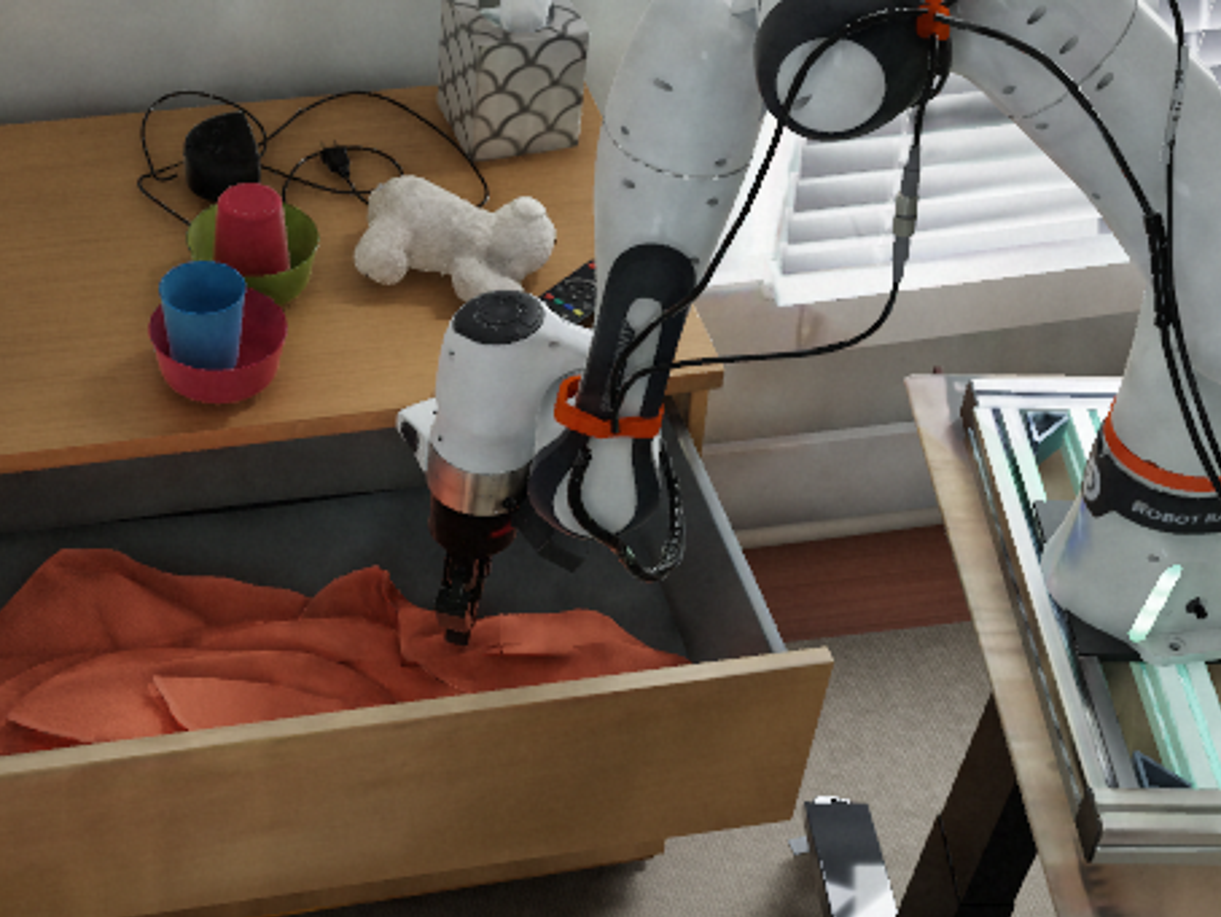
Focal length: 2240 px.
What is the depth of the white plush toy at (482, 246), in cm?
199.5
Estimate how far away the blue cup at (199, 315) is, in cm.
186.7
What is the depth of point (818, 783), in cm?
259.0
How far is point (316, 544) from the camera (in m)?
2.124
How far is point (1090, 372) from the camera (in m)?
2.816
